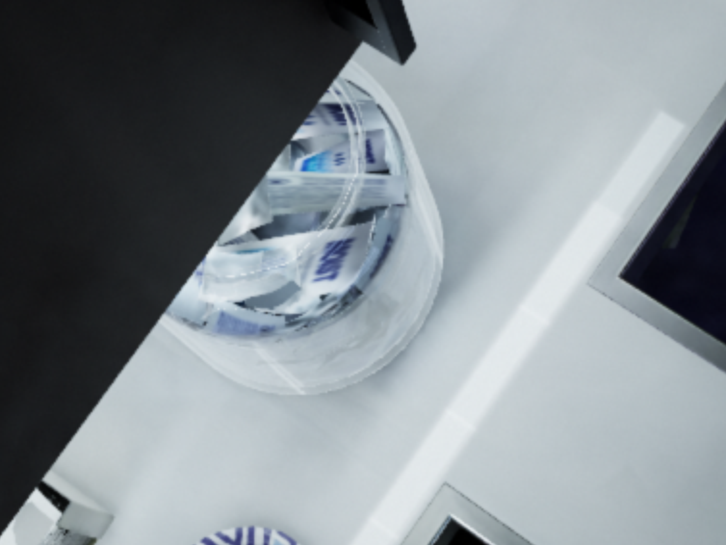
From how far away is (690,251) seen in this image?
66.23 inches

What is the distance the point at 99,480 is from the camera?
133.4cm

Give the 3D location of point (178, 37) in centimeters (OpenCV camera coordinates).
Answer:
(-6.1, -7.7, 58.5)

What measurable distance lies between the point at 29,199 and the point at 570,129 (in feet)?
2.73

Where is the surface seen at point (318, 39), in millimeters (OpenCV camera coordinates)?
(-17, -91, 692)

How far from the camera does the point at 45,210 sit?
57.5cm

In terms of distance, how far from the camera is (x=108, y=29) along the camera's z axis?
541 millimetres

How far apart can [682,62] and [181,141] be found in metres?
0.78

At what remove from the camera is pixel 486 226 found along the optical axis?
133.8cm

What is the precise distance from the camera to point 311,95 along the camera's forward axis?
71.9 centimetres

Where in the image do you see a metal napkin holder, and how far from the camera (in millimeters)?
(87, 515), 1261 millimeters

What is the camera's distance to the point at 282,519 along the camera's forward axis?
1.31 metres

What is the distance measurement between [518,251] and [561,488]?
0.588 ft

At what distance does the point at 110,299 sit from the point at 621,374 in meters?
0.69

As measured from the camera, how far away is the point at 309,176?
46.41 inches
